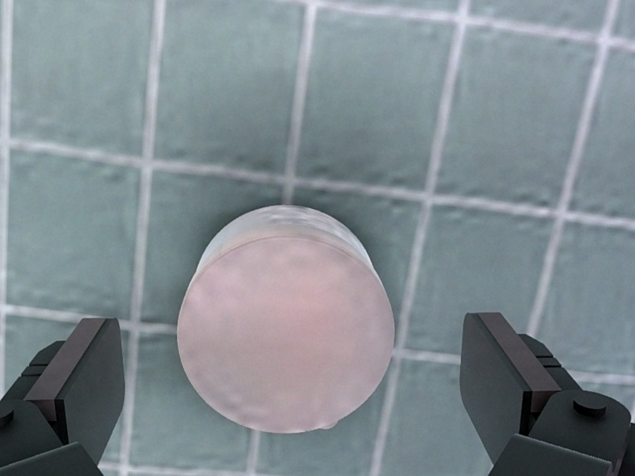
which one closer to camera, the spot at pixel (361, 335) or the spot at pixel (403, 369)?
the spot at pixel (361, 335)
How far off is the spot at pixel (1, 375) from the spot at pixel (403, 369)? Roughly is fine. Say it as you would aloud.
twelve centimetres
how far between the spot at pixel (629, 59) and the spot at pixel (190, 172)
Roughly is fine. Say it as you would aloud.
twelve centimetres
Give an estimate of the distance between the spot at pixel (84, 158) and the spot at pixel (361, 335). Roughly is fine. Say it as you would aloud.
nine centimetres
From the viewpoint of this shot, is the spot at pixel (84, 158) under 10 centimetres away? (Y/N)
N
